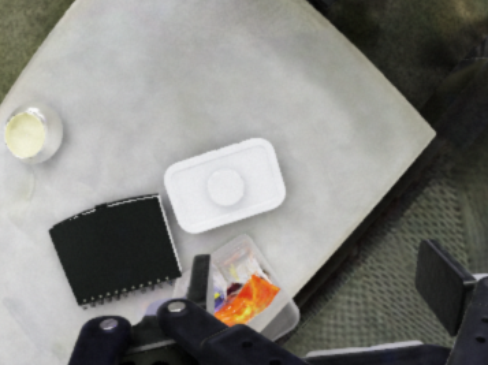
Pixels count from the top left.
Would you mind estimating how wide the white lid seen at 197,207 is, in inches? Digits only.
4.1
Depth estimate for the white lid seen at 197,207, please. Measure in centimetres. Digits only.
60.9
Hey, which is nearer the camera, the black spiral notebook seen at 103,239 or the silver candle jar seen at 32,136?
silver candle jar
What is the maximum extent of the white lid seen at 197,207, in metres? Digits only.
0.158
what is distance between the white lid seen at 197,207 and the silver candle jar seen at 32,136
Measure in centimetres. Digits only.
25.5
